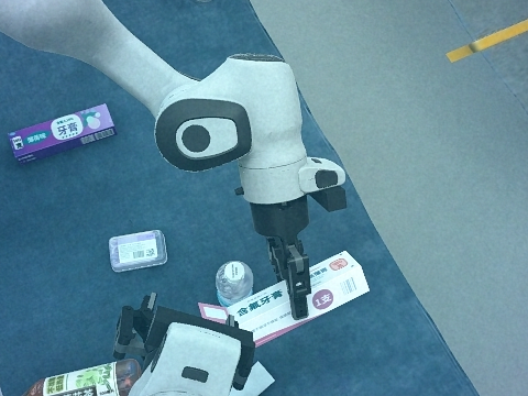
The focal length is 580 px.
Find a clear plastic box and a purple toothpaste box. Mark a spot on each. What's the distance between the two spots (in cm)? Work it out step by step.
Clear plastic box: at (131, 253), depth ≈ 102.5 cm
Purple toothpaste box: at (89, 128), depth ≈ 109.9 cm
Difference in the image plane ≈ 25.2 cm
Depth difference = 109.9 - 102.5 = 7.4 cm
Distance = sqrt(difference in the image plane^2 + depth difference^2) = sqrt(25.2^2 + 7.4^2) = 26.3 cm
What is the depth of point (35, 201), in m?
1.068
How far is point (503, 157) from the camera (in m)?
2.090
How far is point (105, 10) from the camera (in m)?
0.684
